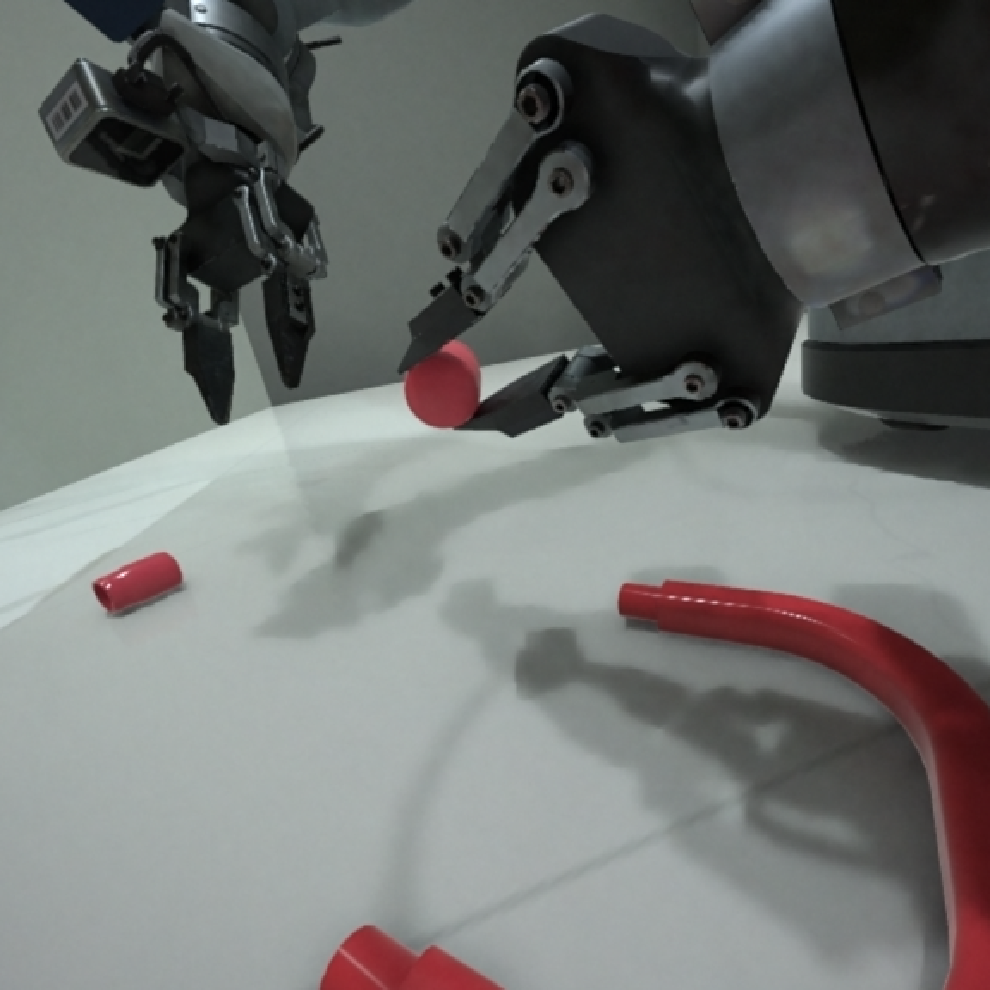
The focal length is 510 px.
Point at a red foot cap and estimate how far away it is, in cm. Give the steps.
Pixel: (447, 372)
Edge pixels: (411, 412), (479, 367)
Apparent size = sqrt((479 - 411)^2 + (412 - 367)^2) = 82 px
Physical size: about 3.1 cm
Depth = focal length * physical size / apparent size = 510 * 3.1 / 82 = 19.3 cm
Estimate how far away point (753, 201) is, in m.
0.084
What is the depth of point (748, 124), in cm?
7.9
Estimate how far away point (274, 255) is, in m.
0.270
